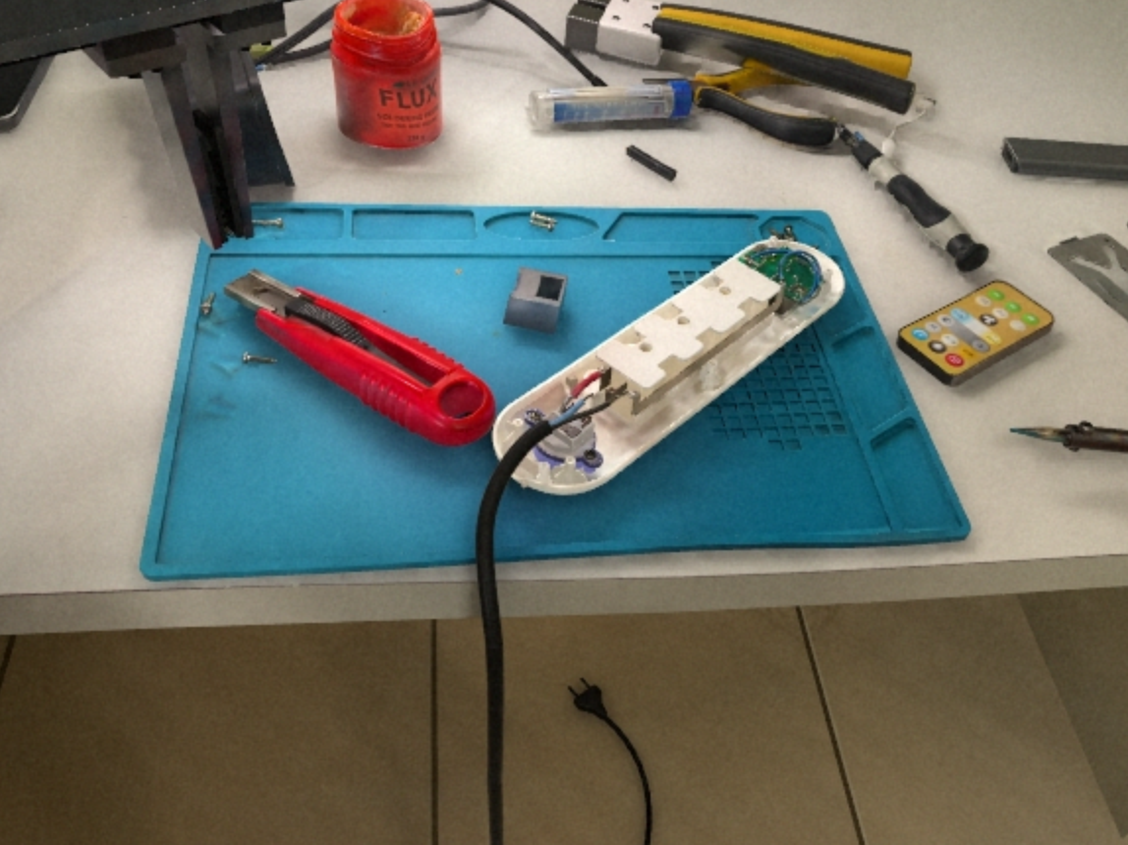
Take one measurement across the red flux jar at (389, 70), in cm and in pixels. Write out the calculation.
True span ≈ 5.6 cm
Edge pixels: (334, 72), (442, 69)
Apparent span = √((442 − 334)² + (72 − 69)²) = 108 px
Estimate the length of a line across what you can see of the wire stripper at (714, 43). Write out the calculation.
True span ≈ 22.1 cm
Edge pixels: (567, 14), (915, 83)
Apparent span = √((915 − 567)² + (83 − 14)²) = 355 px
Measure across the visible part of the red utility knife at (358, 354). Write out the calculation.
True span ≈ 3.3 cm
Edge pixels: (340, 386), (378, 322)
Apparent span = √((378 − 340)² + (386 − 322)²) = 74 px
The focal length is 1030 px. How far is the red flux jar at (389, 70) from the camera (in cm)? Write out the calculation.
Distance = focal length × true span / apparent span = 1030 × 5.6 / 108 = 53.4 cm
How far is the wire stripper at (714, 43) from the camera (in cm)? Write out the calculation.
Distance = focal length × true span / apparent span = 1030 × 22.1 / 355 = 64.1 cm
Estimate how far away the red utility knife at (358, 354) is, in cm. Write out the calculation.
Distance = focal length × true span / apparent span = 1030 × 3.3 / 74 = 45.9 cm
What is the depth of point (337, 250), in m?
0.499
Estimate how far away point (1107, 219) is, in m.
0.619
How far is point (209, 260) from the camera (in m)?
0.484
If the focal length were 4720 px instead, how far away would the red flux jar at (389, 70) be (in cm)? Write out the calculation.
Distance = focal length × true span / apparent span = 4720 × 5.6 / 108 = 244.7 cm
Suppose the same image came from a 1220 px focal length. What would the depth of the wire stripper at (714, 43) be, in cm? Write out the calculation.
Distance = focal length × true span / apparent span = 1220 × 22.1 / 355 = 75.9 cm
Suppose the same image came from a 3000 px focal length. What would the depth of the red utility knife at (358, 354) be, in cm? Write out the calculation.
Distance = focal length × true span / apparent span = 3000 × 3.3 / 74 = 133.8 cm
